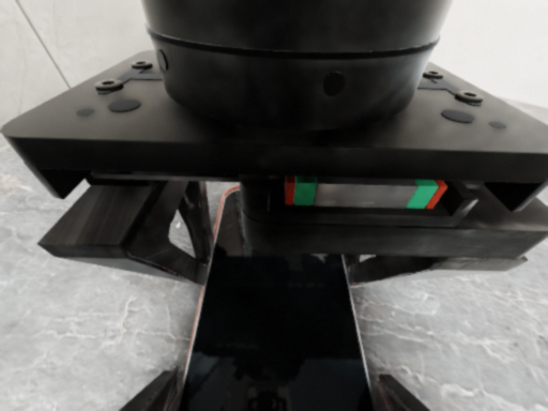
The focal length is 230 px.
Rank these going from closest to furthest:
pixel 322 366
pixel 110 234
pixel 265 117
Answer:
1. pixel 265 117
2. pixel 110 234
3. pixel 322 366

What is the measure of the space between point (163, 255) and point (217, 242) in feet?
0.18

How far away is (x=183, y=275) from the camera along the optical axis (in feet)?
0.30

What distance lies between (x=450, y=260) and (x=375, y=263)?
0.113 feet

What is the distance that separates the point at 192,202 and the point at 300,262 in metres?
0.06

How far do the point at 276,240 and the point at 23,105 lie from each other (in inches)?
14.37

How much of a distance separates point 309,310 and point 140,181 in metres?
0.09

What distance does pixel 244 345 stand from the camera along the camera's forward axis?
9.6 cm

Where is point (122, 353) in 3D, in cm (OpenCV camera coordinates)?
(-7.0, 6.8, 10.8)

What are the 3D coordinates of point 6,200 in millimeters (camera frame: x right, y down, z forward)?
(-187, -3, 164)

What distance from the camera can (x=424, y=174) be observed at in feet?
0.14

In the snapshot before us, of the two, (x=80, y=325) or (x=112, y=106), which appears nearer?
(x=112, y=106)

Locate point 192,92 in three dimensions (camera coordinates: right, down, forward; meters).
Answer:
(-0.014, -0.019, 0.039)

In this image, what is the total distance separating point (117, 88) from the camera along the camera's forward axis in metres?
0.05

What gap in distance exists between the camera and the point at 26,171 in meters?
0.18

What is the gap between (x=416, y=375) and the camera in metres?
0.10

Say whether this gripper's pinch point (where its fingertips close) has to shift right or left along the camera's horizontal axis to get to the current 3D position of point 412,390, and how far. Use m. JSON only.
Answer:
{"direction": "right", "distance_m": 0.059}

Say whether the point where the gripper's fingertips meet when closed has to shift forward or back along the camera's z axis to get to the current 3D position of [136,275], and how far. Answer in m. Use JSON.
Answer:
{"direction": "forward", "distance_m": 0.047}

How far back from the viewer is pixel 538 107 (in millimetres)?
266

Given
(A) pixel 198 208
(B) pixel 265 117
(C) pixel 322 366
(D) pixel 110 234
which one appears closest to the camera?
(B) pixel 265 117

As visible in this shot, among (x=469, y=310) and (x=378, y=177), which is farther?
(x=469, y=310)

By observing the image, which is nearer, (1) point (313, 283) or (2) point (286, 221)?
(2) point (286, 221)

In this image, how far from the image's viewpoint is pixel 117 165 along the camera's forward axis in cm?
4.1

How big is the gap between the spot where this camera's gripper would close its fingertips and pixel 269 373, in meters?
0.007

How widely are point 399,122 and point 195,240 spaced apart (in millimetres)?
104

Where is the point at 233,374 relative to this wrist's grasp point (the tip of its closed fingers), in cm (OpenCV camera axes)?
(-1.6, -0.2, 0.5)

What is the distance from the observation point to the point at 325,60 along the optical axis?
0.03 m
